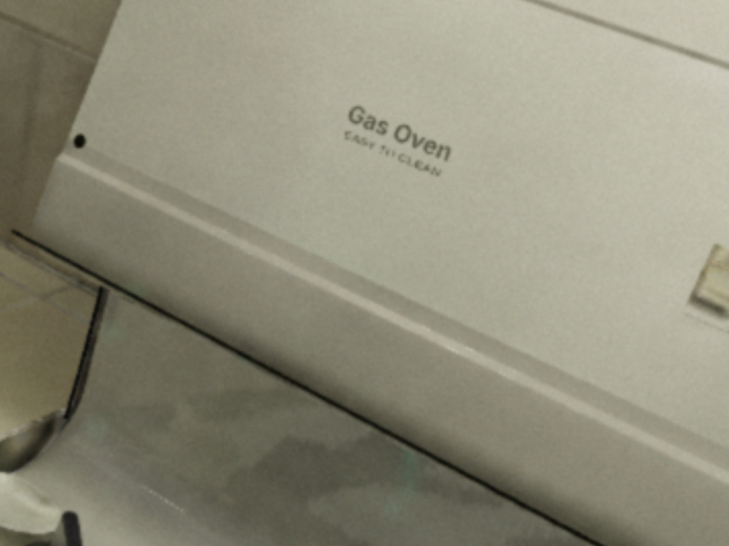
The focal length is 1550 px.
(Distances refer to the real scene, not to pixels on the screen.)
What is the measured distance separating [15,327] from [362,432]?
20.6cm

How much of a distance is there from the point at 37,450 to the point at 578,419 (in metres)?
0.265

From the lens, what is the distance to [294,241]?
1.646 ft

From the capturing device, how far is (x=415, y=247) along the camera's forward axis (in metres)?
0.483

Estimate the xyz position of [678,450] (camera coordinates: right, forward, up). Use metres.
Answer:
(0.087, 0.443, -0.049)

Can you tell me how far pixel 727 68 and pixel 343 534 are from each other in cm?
22.5

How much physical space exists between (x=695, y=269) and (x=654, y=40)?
6.7cm

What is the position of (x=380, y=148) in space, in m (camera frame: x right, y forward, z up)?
(0.005, 0.491, 0.039)

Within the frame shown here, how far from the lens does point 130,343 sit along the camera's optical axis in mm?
614

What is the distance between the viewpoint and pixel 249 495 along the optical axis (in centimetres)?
59.1

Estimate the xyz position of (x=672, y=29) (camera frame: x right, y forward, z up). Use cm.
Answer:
(8.7, 45.3, 6.9)

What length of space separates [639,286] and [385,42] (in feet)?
0.370

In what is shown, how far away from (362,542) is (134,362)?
0.393 feet

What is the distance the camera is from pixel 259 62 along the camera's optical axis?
1.683ft

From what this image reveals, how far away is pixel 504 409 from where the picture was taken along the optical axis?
464 mm

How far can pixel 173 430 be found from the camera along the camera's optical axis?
607mm

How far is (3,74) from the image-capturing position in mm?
742

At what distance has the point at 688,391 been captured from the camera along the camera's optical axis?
0.444m
